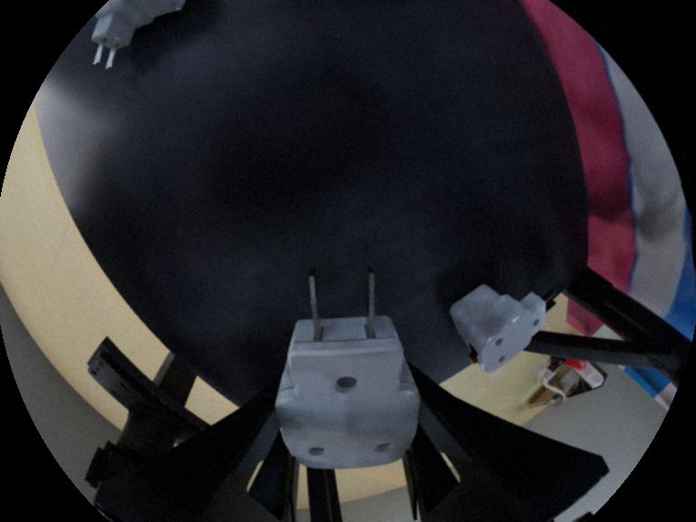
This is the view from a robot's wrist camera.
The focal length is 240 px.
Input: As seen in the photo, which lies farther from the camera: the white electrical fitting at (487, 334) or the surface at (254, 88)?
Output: Farther: the white electrical fitting at (487, 334)
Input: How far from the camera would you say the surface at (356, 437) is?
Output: Its depth is about 2.4 inches.
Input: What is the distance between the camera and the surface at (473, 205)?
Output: 5.6 inches from the camera.
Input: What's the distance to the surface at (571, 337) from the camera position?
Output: Approximately 6.4 inches.
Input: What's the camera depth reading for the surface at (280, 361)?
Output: Looks like 6.7 inches.
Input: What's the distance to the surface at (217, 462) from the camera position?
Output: Approximately 1.2 inches.
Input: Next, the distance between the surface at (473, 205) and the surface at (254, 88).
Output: ~5.9 inches
